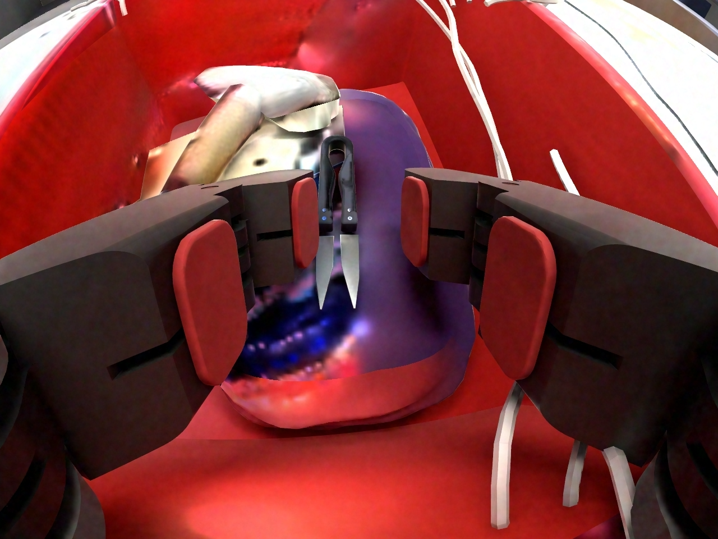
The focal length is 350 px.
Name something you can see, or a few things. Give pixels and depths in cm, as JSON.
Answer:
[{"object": "white cord", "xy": [499, 452], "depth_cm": 6.6}, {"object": "black thread snips", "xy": [325, 221], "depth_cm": 17.4}]

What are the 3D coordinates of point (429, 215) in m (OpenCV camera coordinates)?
(0.025, -0.019, 0.124)

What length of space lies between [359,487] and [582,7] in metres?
0.333

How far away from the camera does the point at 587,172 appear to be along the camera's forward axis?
13.0 centimetres

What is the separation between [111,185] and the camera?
7.16 inches

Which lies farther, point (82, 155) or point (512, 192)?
point (82, 155)

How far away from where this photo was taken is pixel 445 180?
4.55 inches

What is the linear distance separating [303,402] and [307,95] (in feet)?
0.552

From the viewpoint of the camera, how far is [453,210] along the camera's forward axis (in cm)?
11.8

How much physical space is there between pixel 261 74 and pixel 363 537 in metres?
0.244

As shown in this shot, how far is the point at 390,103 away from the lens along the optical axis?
0.816 feet

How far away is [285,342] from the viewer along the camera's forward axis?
15.7cm

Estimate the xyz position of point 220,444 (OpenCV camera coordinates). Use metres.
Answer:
(-0.071, 0.089, 0.153)

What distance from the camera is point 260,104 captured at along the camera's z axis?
20.0 centimetres

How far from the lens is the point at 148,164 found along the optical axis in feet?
0.662

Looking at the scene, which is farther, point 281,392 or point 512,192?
point 281,392

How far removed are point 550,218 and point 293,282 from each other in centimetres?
13.2

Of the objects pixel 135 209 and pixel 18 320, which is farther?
pixel 135 209
